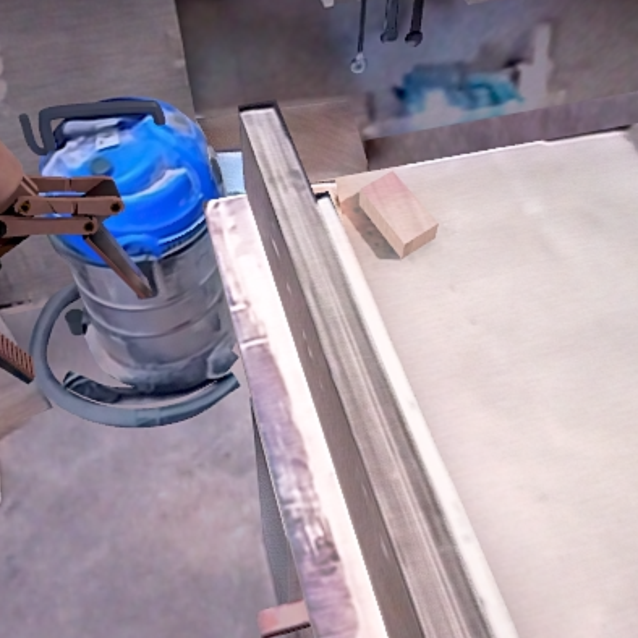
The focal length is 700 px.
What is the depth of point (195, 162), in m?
1.275
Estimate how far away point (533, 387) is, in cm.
61.1
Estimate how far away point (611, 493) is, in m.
0.551
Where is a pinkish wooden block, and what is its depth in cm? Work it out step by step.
Position in the image: (382, 201)
Endpoints: (379, 228), (416, 199)
Size in pixels = √((416 − 379)² + (228 − 199)²) = 47 px
True size ≈ 4.9 cm
Depth = focal length × true size ÷ size in pixels = 700 × 4.9 ÷ 47 = 73.0 cm
